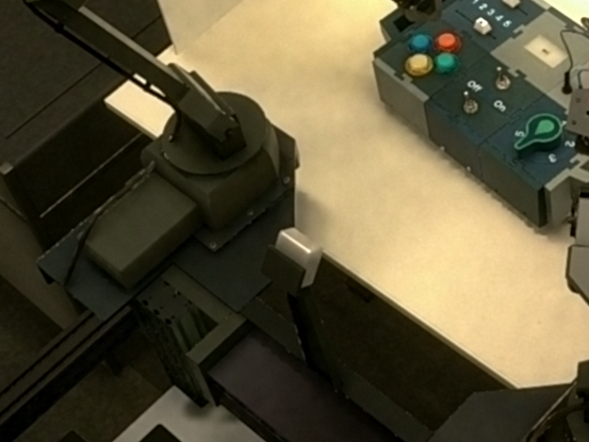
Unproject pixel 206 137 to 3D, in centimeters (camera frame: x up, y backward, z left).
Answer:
(9.4, -164.6, 10.0)

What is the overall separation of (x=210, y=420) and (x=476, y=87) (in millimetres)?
514

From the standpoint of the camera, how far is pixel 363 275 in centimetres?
173.8

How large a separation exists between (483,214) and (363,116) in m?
0.229

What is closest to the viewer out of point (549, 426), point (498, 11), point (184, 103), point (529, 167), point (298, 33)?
point (549, 426)

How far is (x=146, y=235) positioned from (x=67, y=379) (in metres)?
0.179

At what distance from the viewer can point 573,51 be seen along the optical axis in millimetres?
1773

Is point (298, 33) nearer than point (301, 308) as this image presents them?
No

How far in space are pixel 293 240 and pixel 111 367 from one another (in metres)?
1.292

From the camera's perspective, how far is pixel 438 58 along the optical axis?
70.66 inches

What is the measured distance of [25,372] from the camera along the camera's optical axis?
5.306ft

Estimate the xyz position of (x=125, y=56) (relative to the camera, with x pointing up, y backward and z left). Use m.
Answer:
(0.168, -1.491, 0.173)

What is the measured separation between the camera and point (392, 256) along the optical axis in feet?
5.731

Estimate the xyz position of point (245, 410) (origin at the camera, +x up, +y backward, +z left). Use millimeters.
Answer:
(-206, -1587, 53)

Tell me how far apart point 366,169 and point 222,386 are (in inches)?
15.10

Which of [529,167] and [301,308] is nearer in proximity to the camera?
[301,308]

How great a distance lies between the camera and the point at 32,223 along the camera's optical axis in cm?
223.7

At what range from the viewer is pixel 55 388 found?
63.53 inches

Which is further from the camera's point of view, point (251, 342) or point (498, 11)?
point (498, 11)

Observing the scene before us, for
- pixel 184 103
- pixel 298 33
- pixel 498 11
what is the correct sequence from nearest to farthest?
pixel 184 103 → pixel 498 11 → pixel 298 33

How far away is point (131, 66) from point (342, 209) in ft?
1.319

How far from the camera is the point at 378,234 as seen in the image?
5.805 ft

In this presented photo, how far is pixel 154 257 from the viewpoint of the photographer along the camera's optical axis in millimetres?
1646
